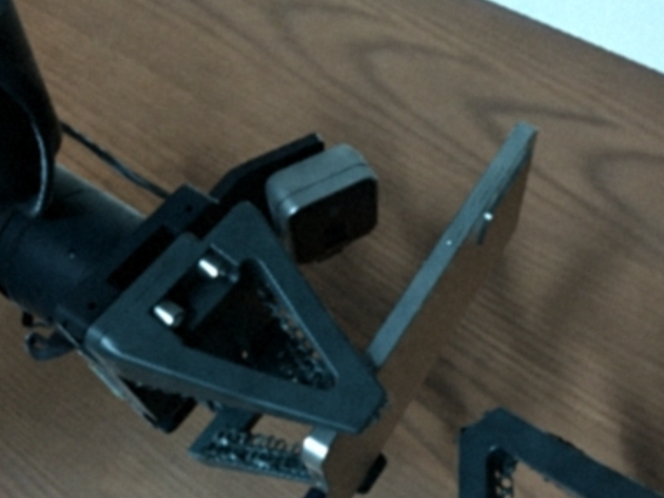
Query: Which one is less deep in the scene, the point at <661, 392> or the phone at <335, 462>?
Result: Looking at the point at <661, 392> and the phone at <335, 462>, what sits nearer the lens is the phone at <335, 462>.
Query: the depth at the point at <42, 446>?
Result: By my estimate, the point at <42, 446> is 0.421 meters from the camera.
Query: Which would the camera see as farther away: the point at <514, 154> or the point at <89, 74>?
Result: Of the point at <514, 154> and the point at <89, 74>, the camera is farther from the point at <89, 74>.
